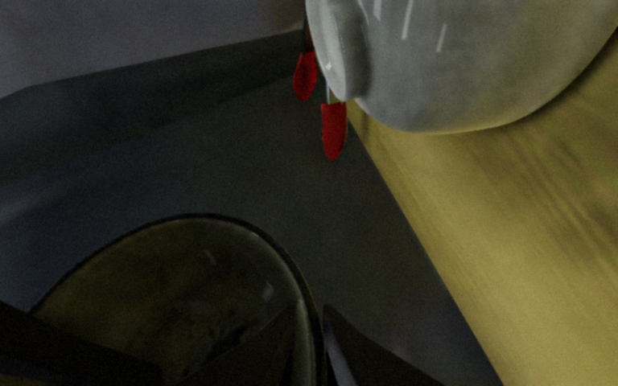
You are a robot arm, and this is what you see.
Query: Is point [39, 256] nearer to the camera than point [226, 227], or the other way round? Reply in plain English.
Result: It's point [226, 227].
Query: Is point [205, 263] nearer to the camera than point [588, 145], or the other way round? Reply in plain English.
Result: It's point [588, 145].
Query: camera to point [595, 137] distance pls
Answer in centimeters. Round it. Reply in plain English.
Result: The camera is 8 centimetres from point [595, 137].
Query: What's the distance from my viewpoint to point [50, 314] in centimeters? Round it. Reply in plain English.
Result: About 9 centimetres from the camera.
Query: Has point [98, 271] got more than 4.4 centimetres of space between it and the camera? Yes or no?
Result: Yes.
